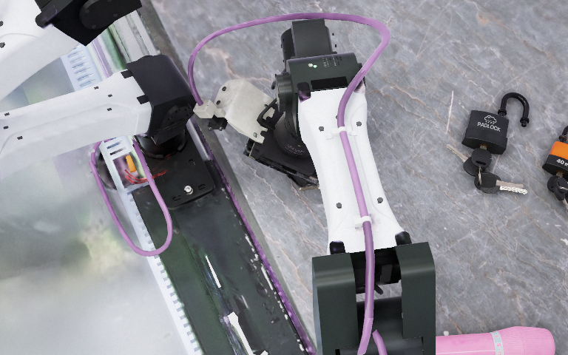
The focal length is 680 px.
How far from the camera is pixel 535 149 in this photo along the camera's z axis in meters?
0.94

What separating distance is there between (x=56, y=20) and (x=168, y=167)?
346 mm

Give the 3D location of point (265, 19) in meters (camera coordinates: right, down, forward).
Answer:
(-0.022, -0.188, 0.812)

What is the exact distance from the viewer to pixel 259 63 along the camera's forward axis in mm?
990

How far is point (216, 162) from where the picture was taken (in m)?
0.95

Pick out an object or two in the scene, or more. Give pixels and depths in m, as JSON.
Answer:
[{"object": "black padlock", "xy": [497, 126], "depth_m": 0.919}, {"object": "keys", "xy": [557, 186], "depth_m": 0.877}]

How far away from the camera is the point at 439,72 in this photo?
98.2cm

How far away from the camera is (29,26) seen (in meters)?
0.58

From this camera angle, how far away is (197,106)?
787 millimetres

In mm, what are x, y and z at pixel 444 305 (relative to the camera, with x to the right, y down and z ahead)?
(202, 160, 853)

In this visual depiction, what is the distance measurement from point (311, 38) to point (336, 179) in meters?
0.22

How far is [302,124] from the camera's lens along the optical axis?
638 mm

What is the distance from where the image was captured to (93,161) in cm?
91.7

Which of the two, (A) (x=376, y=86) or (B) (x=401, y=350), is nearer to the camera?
(B) (x=401, y=350)

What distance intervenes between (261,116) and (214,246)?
0.19 m

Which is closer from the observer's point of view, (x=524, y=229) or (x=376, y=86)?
(x=524, y=229)

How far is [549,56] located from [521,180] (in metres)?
0.21
